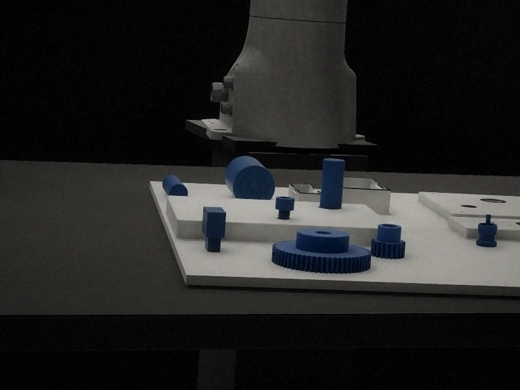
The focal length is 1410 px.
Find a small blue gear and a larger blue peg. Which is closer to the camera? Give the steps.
Small blue gear: pixel (388, 248), depth ≈ 92.8 cm
Larger blue peg: pixel (328, 200), depth ≈ 103.2 cm
Depths: 92.8 < 103.2
Answer: small blue gear
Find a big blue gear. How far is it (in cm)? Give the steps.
Pixel: (314, 251)
Endpoints: (272, 247), (371, 254)
Apparent size = √((371 − 272)² + (254 − 247)²) = 99 px
Real size ≈ 6.2 cm
Depth = focal length × real size ÷ apparent size = 1410 × 6.2 ÷ 99 = 88.3 cm
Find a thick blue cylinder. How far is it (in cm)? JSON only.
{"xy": [256, 186], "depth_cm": 109.9}
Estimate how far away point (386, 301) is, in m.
0.837
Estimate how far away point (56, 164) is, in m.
1.320
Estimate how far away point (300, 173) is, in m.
1.379
